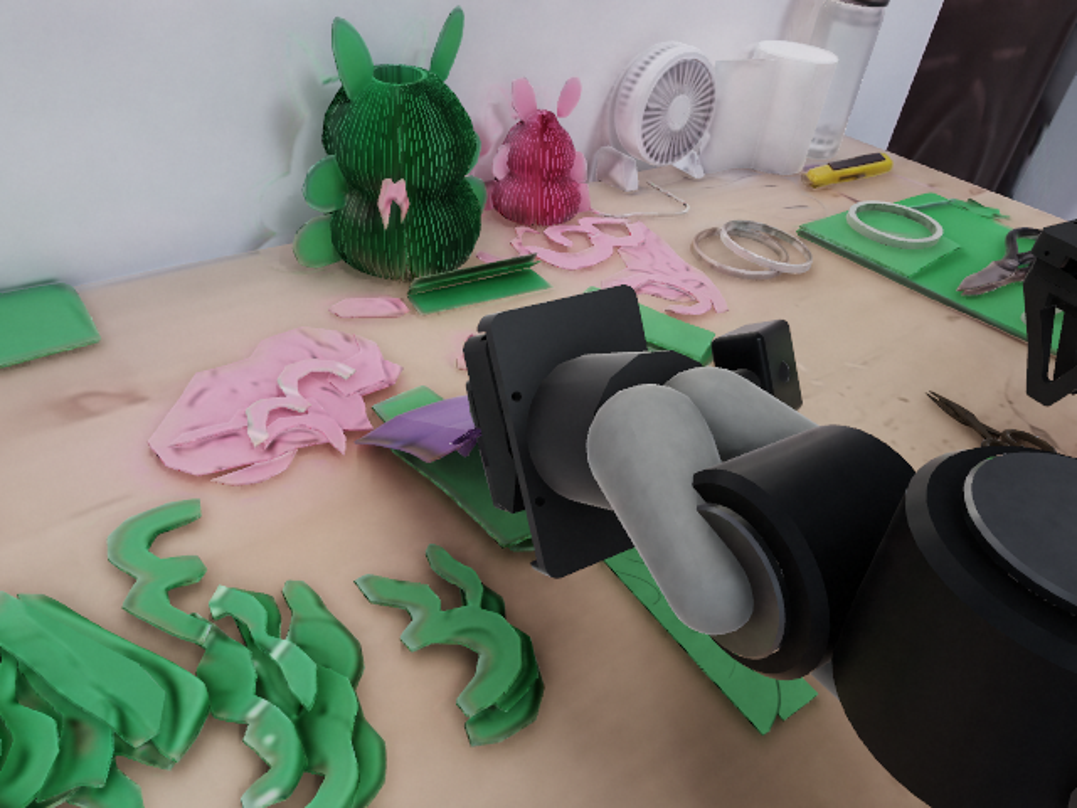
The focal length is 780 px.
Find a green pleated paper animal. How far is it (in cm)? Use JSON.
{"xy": [396, 212], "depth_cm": 55.8}
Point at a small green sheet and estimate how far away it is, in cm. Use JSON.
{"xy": [897, 260], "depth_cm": 68.4}
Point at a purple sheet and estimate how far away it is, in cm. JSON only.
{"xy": [431, 443], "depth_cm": 37.7}
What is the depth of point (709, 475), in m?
0.205
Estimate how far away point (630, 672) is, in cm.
34.5
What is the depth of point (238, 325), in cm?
52.4
